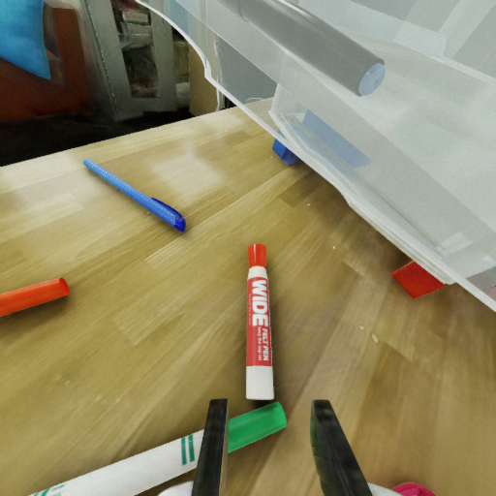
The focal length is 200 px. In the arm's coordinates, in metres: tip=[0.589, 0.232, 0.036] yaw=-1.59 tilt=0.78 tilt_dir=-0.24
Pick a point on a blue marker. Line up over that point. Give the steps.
Blue marker: at (111, 179)
Going straight down, the gripper lands at: (241, 406)
Gap right in the picture ≈ -0.140 m
Gap up in the picture ≈ 0.184 m
Picture right, in the arm's axes = (cos(yaw), sin(yaw)) = (cos(-1.59), sin(-1.59)) = (-0.019, -1.000)
Picture up, in the arm's axes = (-sin(yaw), cos(yaw)) = (1.000, -0.019)
Move = gap right × picture right + gap up × picture up = -0.140 × (-0.019, -1.000) + 0.184 × (1.000, -0.019) = (0.187, 0.137) m
Target = tip + move = (0.589, 0.232) + (0.187, 0.137) = (0.776, 0.369) m
Distance to move = √(0.187² + 0.137²) = 0.232 m
Lined up already (within 0.02 m)? 0.232 ≥ 0.02, so no
